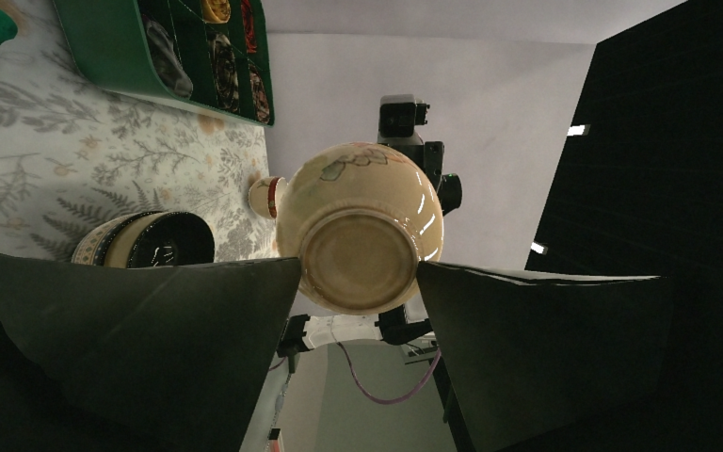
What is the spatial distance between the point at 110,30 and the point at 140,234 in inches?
7.60

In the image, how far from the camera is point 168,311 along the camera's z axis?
0.111ft

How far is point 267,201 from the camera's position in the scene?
512 millimetres

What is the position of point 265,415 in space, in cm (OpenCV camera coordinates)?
(-31.2, 61.4, 67.6)

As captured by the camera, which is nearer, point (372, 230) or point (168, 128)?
point (372, 230)

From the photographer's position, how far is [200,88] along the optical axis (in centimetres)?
31.3

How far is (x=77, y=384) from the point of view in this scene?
0.02 meters

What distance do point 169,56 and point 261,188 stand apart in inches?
11.78

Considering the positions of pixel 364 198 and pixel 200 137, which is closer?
pixel 364 198

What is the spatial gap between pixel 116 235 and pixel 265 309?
241mm

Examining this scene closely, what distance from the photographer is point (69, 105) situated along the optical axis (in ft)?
0.68

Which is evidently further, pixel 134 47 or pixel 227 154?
pixel 227 154

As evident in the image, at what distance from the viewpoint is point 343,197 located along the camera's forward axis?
0.306 ft

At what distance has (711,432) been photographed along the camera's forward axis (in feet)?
0.07

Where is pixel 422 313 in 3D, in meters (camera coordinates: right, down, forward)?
(0.133, 0.191, 0.458)

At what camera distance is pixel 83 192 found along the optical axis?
219 mm

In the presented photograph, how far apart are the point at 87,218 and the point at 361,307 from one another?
31.8 cm

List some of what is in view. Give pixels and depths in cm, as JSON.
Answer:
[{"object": "patterned bowl", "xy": [100, 246], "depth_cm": 18.9}, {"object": "tan bowl", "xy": [345, 218], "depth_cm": 9.4}, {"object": "black patterned rolled cloth", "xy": [224, 95], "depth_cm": 34.6}]
